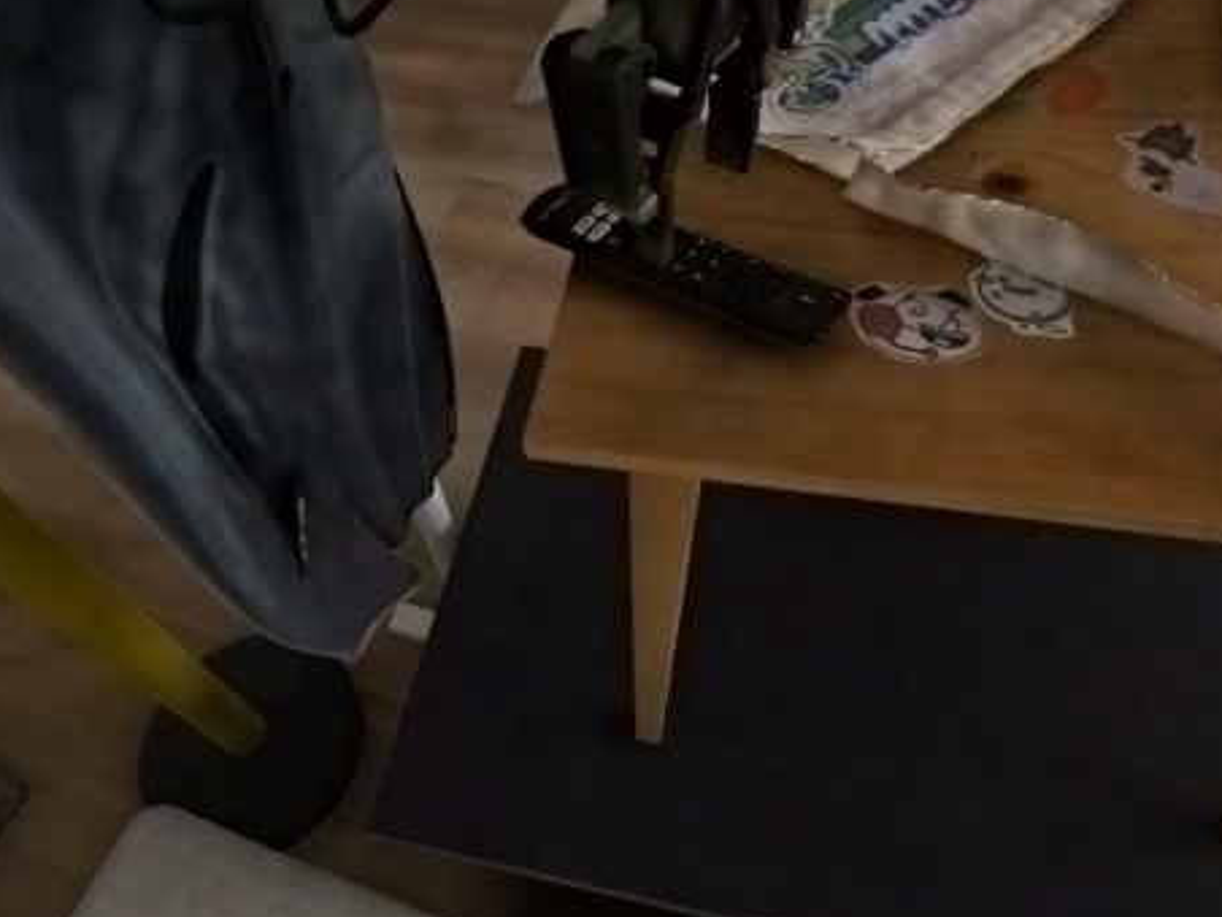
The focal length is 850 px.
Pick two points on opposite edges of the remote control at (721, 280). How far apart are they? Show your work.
Actual size ≈ 15.7 cm
Opposite edges: (527, 206), (837, 324)
Apparent size = √((837 - 527)² + (324 - 206)²) = 332 px
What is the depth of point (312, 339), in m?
0.453
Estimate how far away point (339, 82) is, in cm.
40.6
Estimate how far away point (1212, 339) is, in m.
0.331
